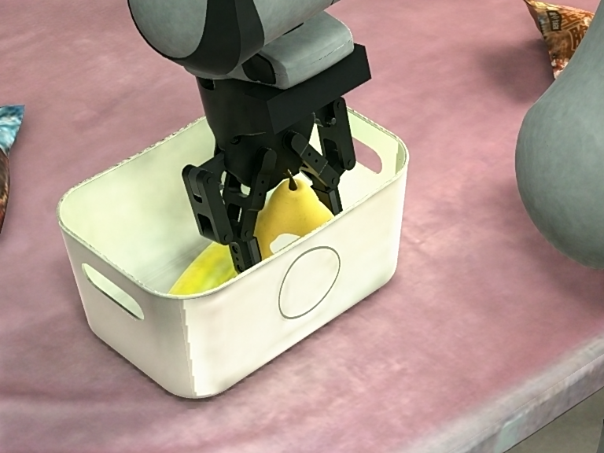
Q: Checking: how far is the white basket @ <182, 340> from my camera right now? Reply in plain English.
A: From the lens, the white basket @ <182, 340> is about 1.33 m away.
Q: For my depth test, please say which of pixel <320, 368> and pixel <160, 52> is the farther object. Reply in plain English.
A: Seen from the camera, of pixel <320, 368> and pixel <160, 52> the further one is pixel <320, 368>.
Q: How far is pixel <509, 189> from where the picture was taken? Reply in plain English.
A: In this image, the depth of pixel <509, 189> is roughly 1.55 m.
